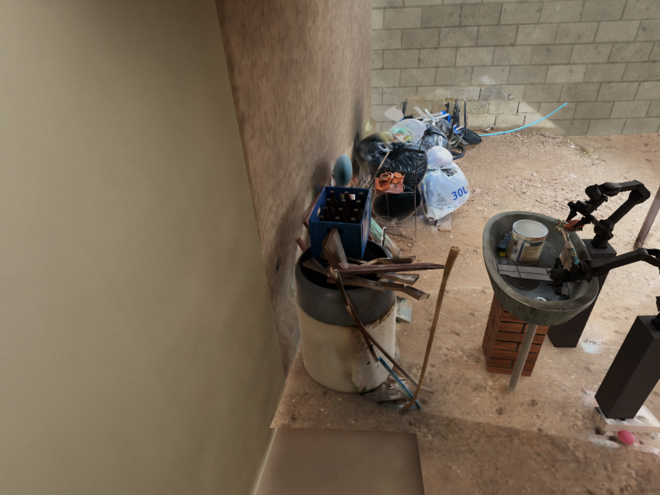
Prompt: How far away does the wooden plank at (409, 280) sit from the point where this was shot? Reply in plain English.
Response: Relative to the camera, the wooden plank at (409, 280) sits at a depth of 2.06 m.

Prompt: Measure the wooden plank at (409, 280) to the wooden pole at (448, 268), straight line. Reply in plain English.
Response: A string stretched from the wooden plank at (409, 280) to the wooden pole at (448, 268) would measure 0.25 m.

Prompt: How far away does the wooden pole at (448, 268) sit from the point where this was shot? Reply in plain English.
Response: The distance between the lens and the wooden pole at (448, 268) is 1.85 m.

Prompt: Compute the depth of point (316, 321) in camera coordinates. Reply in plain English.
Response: The scene depth at point (316, 321) is 2.32 m.

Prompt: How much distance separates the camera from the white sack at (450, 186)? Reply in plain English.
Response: Judging by eye, the white sack at (450, 186) is 3.98 m from the camera.

